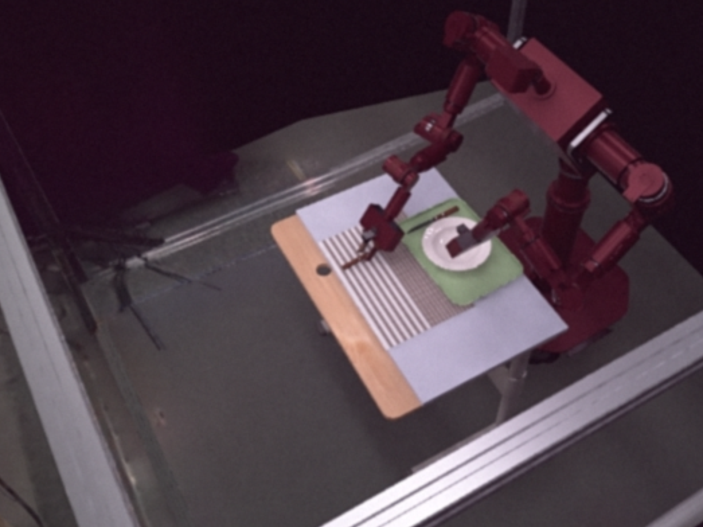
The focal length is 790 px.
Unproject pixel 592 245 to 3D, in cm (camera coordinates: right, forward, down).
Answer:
(94.2, 302.4, -7.1)

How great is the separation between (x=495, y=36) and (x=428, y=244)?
64.6 cm

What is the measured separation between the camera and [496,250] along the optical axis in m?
2.454

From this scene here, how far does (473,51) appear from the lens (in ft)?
7.614

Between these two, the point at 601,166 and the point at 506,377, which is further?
the point at 506,377

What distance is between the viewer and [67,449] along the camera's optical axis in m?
0.835

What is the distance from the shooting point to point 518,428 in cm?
82.8

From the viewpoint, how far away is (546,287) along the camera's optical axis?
9.381 ft

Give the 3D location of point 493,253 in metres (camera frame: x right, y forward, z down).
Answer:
(0.449, 2.448, -0.032)

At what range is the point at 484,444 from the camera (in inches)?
32.22

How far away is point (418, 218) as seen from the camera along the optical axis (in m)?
2.545

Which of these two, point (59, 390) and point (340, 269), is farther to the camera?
point (340, 269)

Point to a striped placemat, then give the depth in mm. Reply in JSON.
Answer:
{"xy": [394, 278], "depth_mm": 2404}

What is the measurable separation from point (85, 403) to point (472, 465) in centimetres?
42.2

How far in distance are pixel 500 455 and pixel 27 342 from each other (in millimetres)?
547

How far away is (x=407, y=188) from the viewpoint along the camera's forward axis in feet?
7.562

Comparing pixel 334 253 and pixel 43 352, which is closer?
pixel 43 352

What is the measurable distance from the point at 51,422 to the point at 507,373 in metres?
1.845
